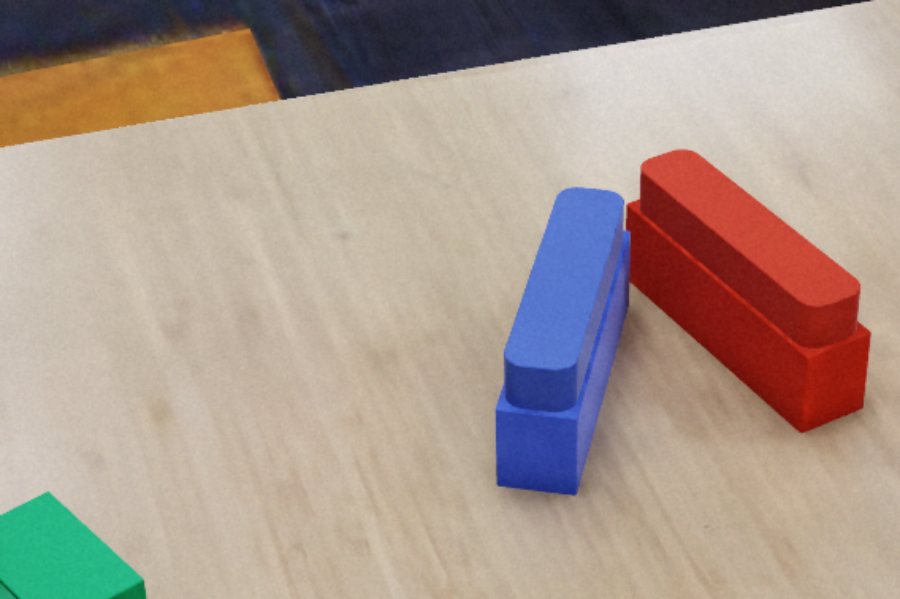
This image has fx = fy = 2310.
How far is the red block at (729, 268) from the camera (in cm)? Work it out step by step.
True span ≈ 12.8 cm
Edges: (640, 189), (865, 388)
Span in pixels = √((865 - 640)² + (388 - 189)²) = 300 px
Depth = focal length · true span / span in pixels = 2310 · 12.8 / 300 = 98.6 cm
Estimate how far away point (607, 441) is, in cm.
91.0
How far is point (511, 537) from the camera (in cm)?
86.5
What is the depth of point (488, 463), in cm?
90.0
